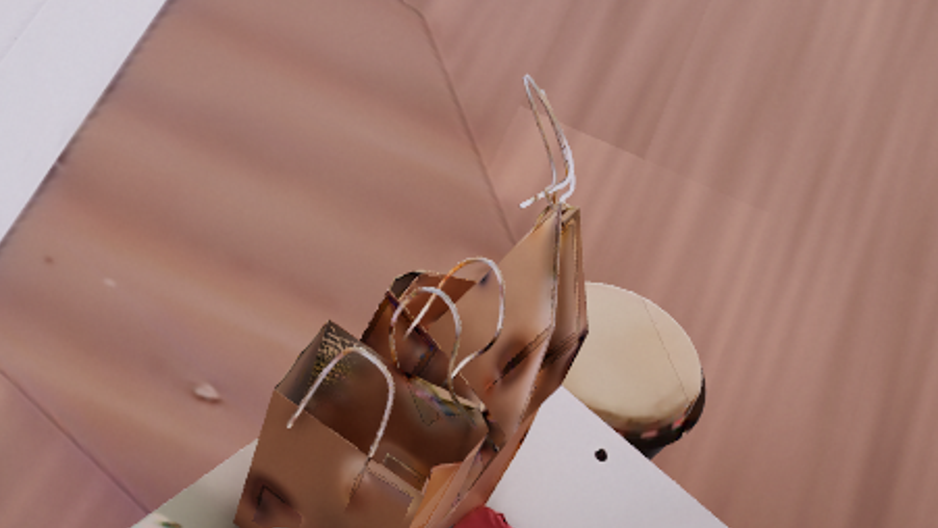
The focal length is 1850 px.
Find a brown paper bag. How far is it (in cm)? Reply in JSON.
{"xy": [344, 491], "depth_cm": 120.9}
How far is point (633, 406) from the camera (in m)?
1.80
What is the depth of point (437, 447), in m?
1.25
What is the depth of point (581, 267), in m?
1.22
